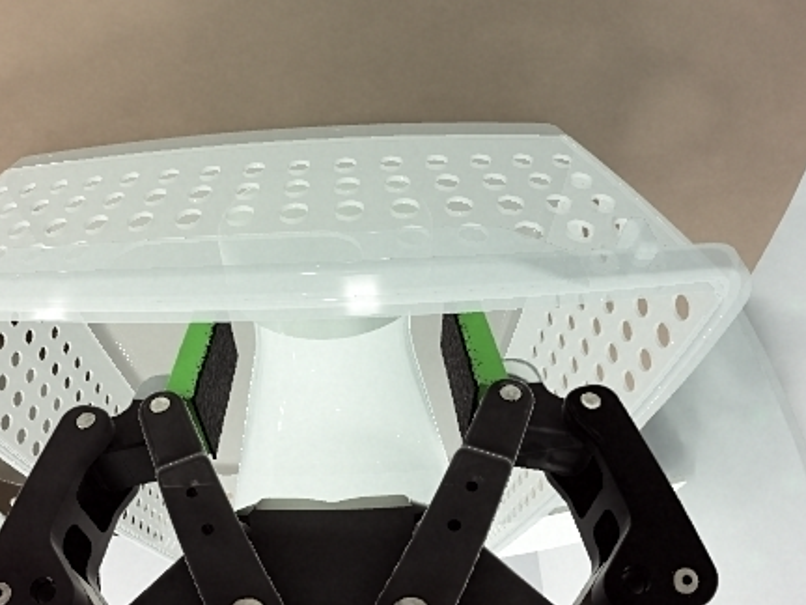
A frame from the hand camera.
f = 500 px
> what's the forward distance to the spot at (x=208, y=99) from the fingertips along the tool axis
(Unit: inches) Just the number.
0.4
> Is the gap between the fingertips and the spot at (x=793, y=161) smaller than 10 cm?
no
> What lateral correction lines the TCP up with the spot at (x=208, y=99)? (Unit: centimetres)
3.6 left
